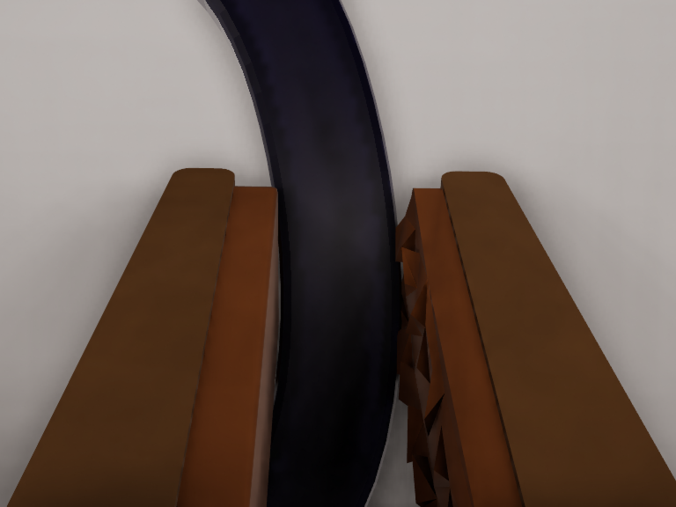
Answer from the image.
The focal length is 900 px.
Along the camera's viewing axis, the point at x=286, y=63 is 64 millimetres out.
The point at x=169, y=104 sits 73 millimetres from the camera.
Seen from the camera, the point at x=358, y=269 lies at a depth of 63 millimetres.
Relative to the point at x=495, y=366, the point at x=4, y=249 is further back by 27 millimetres.
